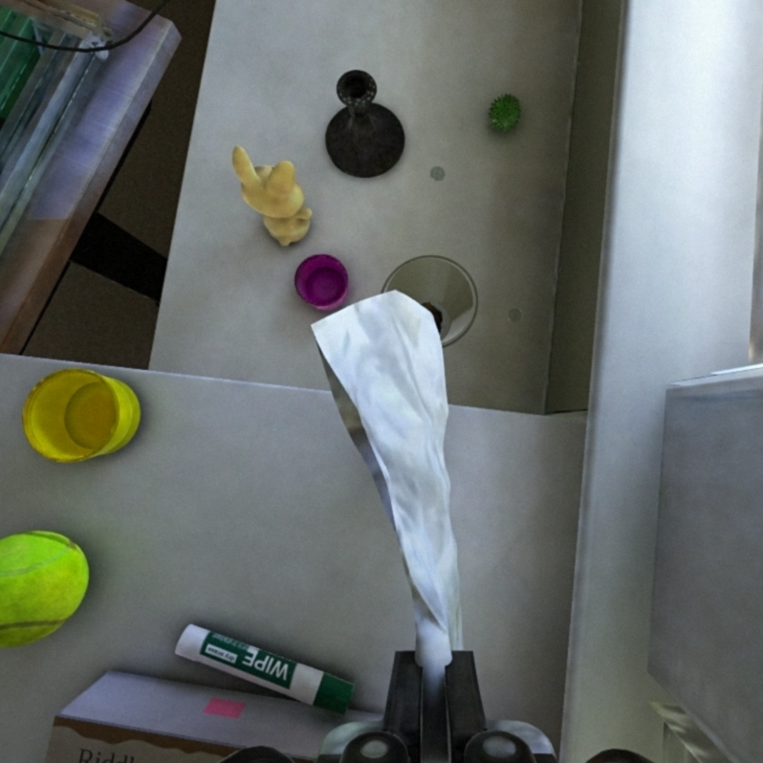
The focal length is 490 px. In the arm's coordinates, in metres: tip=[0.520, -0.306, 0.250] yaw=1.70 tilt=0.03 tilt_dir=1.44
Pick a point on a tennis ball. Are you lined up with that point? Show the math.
Tennis ball: pixel (32, 589)
Where the gripper would land: (420, 523)
Gap right in the picture ~ -0.221 m
Gap up in the picture ~ -0.025 m
Picture right, in the arm's axes = (cos(yaw), sin(yaw)) = (cos(1.70), sin(1.70)) = (-0.129, 0.992)
Picture up, in the arm's axes = (-sin(yaw), cos(yaw)) = (-0.992, -0.129)
Move = gap right * picture right + gap up * picture up = -0.221 * (-0.129, 0.992) + (-0.025) * (-0.992, -0.129) = (0.053, -0.216) m
Goal = tip + move = (0.520, -0.306) + (0.053, -0.216) = (0.573, -0.522) m
Distance to move = sqrt(0.053**2 + (-0.216)**2) = 0.222 m
Lined up (within 0.02 m)? 0.222 >= 0.02, so no
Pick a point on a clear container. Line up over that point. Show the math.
Clear container: pixel (413, 279)
Where the gripper would land: (420, 523)
Gap right in the picture ~ -0.005 m
Gap up in the picture ~ 0.217 m
Picture right, in the arm's axes = (cos(yaw), sin(yaw)) = (cos(1.70), sin(1.70)) = (-0.129, 0.992)
Picture up, in the arm's axes = (-sin(yaw), cos(yaw)) = (-0.992, -0.129)
Move = gap right * picture right + gap up * picture up = -0.005 * (-0.129, 0.992) + 0.217 * (-0.992, -0.129) = (-0.215, -0.033) m
Goal = tip + move = (0.520, -0.306) + (-0.215, -0.033) = (0.305, -0.339) m
Distance to move = sqrt((-0.215)**2 + (-0.033)**2) = 0.218 m
Lined up to begin with (within 0.02 m)? 0.218 >= 0.02, so no
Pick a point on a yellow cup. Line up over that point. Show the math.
Yellow cup: pixel (54, 425)
Where the gripper would land: (420, 523)
Gap right in the picture ~ -0.243 m
Gap up in the picture ~ 0.067 m
Picture right, in the arm's axes = (cos(yaw), sin(yaw)) = (cos(1.70), sin(1.70)) = (-0.129, 0.992)
Picture up, in the arm's axes = (-sin(yaw), cos(yaw)) = (-0.992, -0.129)
Move = gap right * picture right + gap up * picture up = -0.243 * (-0.129, 0.992) + 0.067 * (-0.992, -0.129) = (-0.035, -0.250) m
Goal = tip + move = (0.520, -0.306) + (-0.035, -0.250) = (0.485, -0.556) m
Distance to move = sqrt((-0.035)**2 + (-0.250)**2) = 0.252 m
Lined up to begin with (within 0.02 m)? 0.252 >= 0.02, so no
